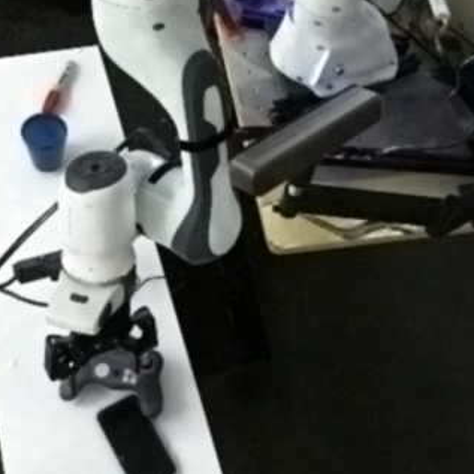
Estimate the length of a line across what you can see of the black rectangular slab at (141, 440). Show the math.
True size ≈ 6.7 cm
Edge pixels: (115, 455), (156, 433)
Size in the image = √((156 − 115)² + (455 − 433)²) = 47 px
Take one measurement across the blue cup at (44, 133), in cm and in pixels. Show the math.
True size ≈ 10.1 cm
Edge pixels: (44, 112), (44, 171)
Size in the image = 171 − 112 = 59 px
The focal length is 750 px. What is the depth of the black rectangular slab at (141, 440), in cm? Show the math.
Depth = focal length × true size ÷ size in the image = 750 × 6.7 ÷ 47 = 106.9 cm
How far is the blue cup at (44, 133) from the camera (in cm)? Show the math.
Depth = focal length × true size ÷ size in the image = 750 × 10.1 ÷ 59 = 128.4 cm
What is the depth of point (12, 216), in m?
1.252
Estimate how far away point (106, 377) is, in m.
1.095
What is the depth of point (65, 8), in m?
2.299
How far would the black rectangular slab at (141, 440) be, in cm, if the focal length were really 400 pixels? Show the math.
Depth = focal length × true size ÷ size in the image = 400 × 6.7 ÷ 47 = 57.0 cm
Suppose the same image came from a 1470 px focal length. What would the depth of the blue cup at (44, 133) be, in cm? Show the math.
Depth = focal length × true size ÷ size in the image = 1470 × 10.1 ÷ 59 = 251.6 cm
